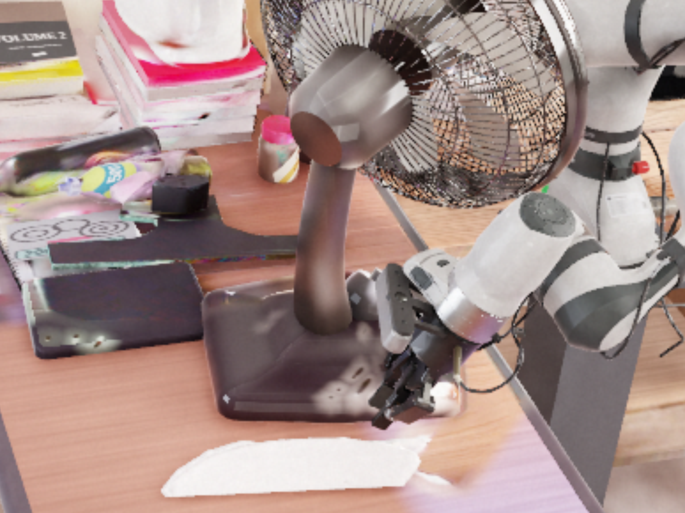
How far away from the viewer does point (613, 174) sit? Tell me briefly.
Measured from the camera, point (613, 174) is 2.50 metres away.
Range to the black desk fan seen at (321, 349)? Answer in a sentence.
The distance from the camera to the black desk fan seen at (321, 349) is 2.32 metres.
How far into the scene is the black tablet case seen at (138, 313), counting from the camera? Answer in a sentence.
From where the picture was taken, the black tablet case seen at (138, 313) is about 2.42 metres away.
